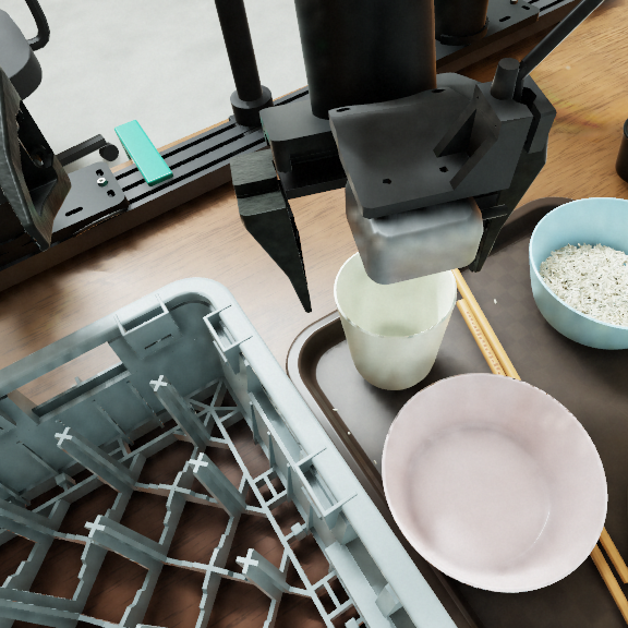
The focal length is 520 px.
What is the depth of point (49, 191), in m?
0.24
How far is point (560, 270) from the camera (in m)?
0.40
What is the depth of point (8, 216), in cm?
42.3
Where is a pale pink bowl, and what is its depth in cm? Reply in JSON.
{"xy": [492, 494], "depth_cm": 32.5}
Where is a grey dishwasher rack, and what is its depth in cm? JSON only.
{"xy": [109, 412], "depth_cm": 34.1}
